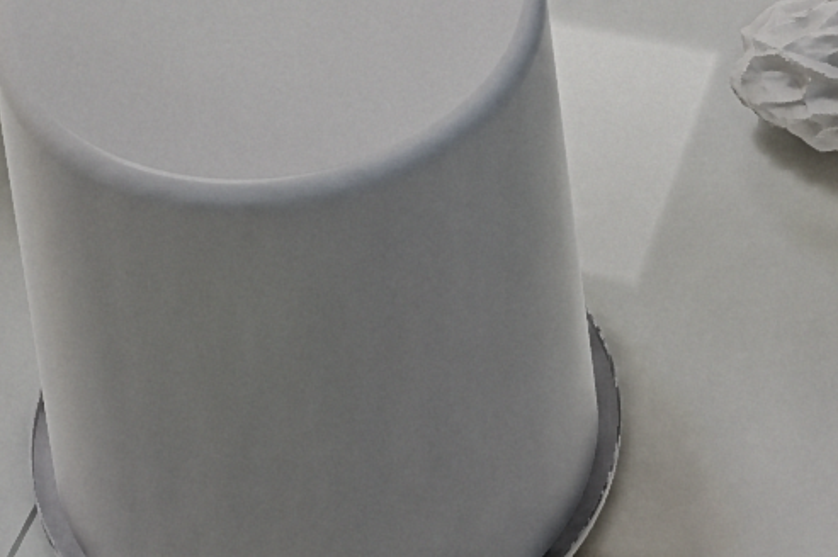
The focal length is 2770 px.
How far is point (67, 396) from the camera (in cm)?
97.9
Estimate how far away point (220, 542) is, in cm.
97.8
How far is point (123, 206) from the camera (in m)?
0.875
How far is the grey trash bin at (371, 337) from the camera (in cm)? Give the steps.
Real size ≈ 18.7 cm
Edge pixels: (17, 225), (569, 174)
Apparent size = √((569 - 17)² + (225 - 174)²) = 554 px
Distance from the camera = focal length · real size / apparent size = 2770 · 18.7 / 554 = 93.5 cm
